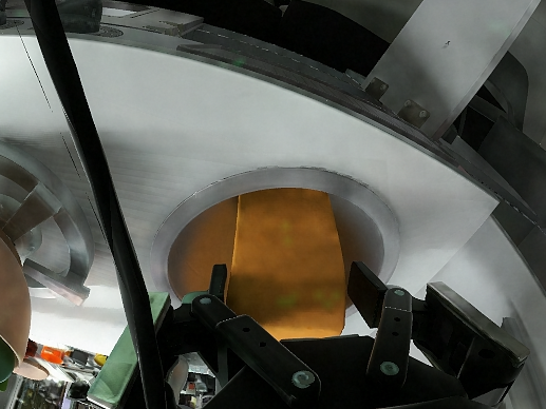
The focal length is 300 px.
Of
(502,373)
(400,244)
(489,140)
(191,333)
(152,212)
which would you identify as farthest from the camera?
(489,140)

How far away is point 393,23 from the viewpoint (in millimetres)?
849

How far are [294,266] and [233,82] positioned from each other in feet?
0.293

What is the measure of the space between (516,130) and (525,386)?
45.5cm

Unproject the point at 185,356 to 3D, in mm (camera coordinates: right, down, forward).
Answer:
(-75, 132, 233)

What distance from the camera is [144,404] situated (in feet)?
0.196

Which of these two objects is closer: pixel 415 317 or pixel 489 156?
pixel 415 317

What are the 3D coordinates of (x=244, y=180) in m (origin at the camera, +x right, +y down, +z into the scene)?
(-0.014, -0.012, 0.147)

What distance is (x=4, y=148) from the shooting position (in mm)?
112

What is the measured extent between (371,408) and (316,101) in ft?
0.382

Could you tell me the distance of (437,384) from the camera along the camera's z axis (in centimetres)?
7.1

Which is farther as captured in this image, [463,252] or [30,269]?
[463,252]

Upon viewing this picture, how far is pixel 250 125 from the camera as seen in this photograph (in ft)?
0.433

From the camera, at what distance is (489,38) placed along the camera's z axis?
8.14 inches

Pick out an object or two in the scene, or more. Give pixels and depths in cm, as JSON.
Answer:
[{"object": "cabinet door", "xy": [459, 2], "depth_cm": 25.3}, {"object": "bowl", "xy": [0, 298], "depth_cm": 9.2}]

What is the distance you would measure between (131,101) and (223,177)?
0.187 feet

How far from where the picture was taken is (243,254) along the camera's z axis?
0.147m

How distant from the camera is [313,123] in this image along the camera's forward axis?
0.134 metres
